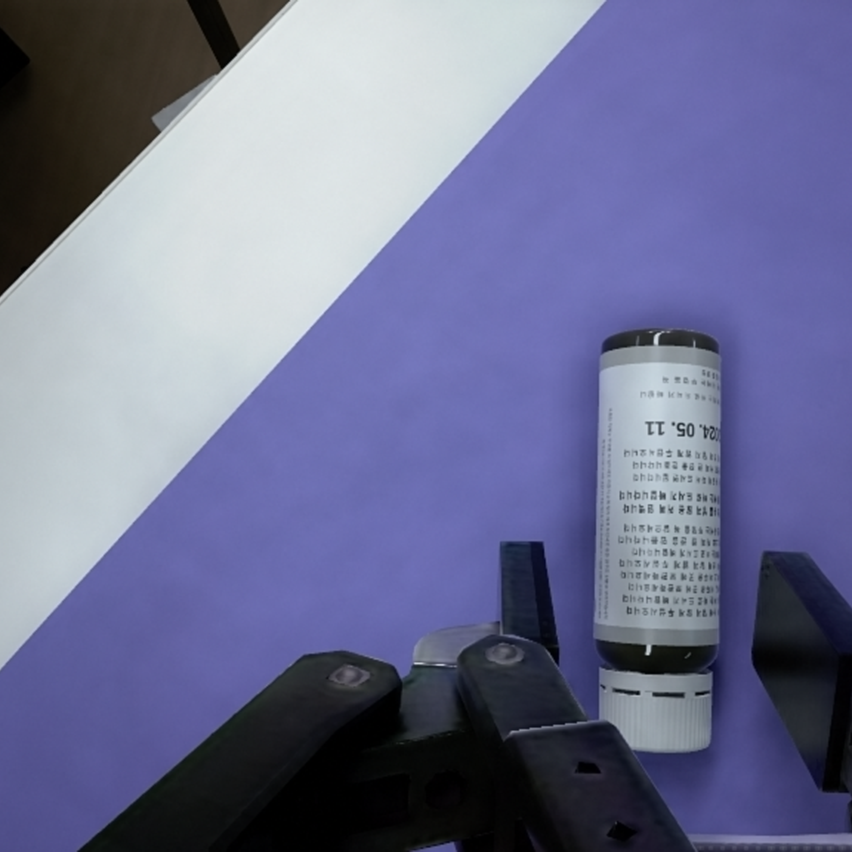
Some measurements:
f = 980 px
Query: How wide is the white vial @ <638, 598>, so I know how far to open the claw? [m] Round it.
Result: 0.02 m
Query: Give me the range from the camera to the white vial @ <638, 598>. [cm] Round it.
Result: 18 cm
